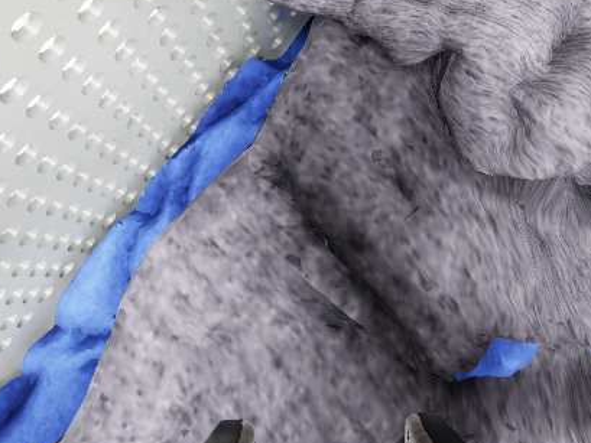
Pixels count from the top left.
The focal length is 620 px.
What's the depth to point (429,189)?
15.7 centimeters

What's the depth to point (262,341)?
17.2 centimeters

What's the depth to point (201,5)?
14.9 centimeters

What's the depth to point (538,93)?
14.1 centimeters

